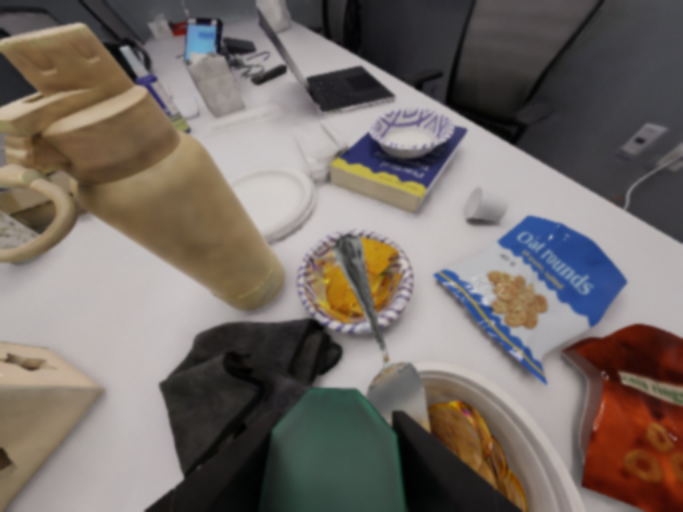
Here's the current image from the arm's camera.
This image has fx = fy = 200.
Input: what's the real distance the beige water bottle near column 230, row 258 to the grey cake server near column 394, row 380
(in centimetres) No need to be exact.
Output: My estimate is 19 cm.
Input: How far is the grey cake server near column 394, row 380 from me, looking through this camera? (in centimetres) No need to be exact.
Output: Somewhere near 17 cm.
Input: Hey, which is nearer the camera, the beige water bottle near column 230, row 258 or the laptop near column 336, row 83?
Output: Closer: the beige water bottle
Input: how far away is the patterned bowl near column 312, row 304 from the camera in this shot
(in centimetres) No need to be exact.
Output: Its depth is about 24 cm.
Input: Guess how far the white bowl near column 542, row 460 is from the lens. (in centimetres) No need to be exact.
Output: 15 cm or so.
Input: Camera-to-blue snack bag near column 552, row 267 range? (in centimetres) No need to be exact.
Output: Roughly 25 cm.
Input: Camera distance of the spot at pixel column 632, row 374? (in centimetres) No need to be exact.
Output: Depth: 18 cm.
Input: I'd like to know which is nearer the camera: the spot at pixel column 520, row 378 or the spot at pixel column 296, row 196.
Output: That's the spot at pixel column 520, row 378.
